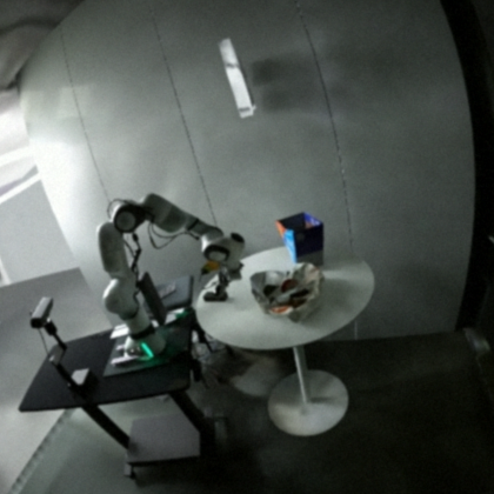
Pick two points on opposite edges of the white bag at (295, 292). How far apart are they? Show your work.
Physical size ≈ 28.5 cm
Endpoints: (256, 302), (322, 287)
Size in pixels = √((322 - 256)² + (302 - 287)²) = 68 px
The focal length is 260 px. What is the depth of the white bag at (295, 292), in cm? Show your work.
Distance from the camera = focal length · physical size / size in pixels = 260 · 28.5 / 68 = 109.0 cm
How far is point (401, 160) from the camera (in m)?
1.36
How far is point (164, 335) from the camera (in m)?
1.27
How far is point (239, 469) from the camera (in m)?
1.47
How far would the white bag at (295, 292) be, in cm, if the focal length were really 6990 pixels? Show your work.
Distance from the camera = focal length · physical size / size in pixels = 6990 · 28.5 / 68 = 2929.6 cm
